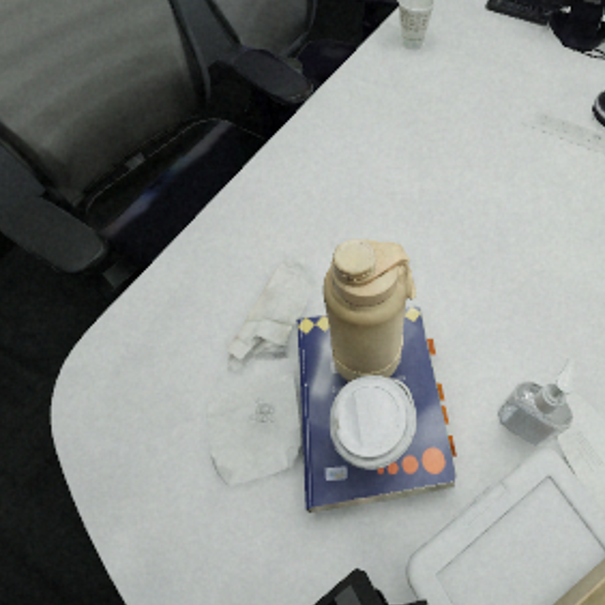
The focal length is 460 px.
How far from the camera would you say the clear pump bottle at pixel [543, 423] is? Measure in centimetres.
Its depth is about 53.6 centimetres.
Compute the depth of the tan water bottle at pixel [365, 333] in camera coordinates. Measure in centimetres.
48.7 centimetres, roughly.
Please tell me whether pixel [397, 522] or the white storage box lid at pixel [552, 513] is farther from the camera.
My answer is pixel [397, 522].
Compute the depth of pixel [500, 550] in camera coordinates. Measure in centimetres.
The camera is 47.1 centimetres from pixel [500, 550].
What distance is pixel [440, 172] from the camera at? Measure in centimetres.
Depth: 85.0 centimetres.
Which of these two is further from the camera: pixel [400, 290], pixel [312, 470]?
It would be pixel [312, 470].
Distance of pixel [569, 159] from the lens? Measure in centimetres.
82.9 centimetres from the camera.
